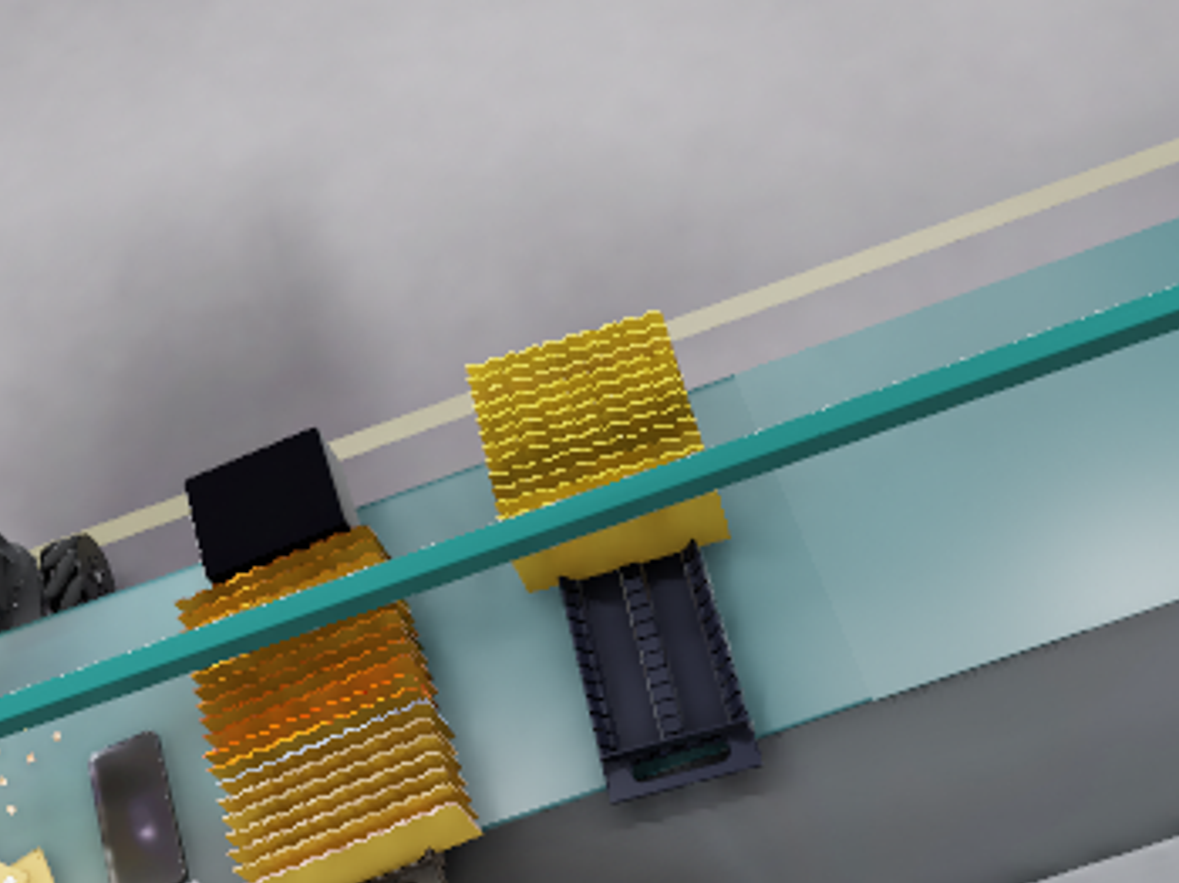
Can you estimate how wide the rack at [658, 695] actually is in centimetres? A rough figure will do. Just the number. 14
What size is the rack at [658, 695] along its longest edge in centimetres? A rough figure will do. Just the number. 22
